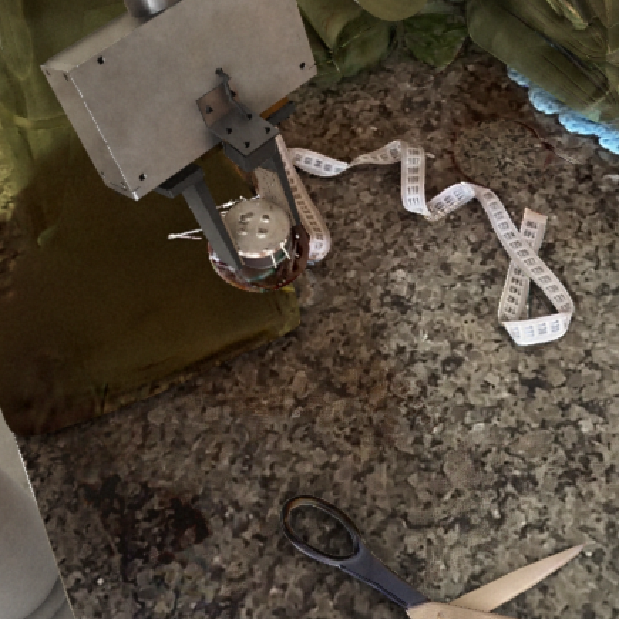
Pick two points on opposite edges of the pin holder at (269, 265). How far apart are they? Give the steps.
True size ≈ 6.4 cm
Edge pixels: (247, 290), (272, 202)
Size in pixels = √((272 - 247)² + (290 - 202)²) = 91 px
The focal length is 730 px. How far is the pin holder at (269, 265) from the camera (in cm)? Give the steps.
Distance = focal length · true size / size in pixels = 730 · 6.4 / 91 = 51.3 cm
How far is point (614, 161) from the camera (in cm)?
62.6
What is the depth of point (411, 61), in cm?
70.1
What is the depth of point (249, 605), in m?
0.47
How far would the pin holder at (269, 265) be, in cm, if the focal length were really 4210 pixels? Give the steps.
Distance = focal length · true size / size in pixels = 4210 · 6.4 / 91 = 296.1 cm
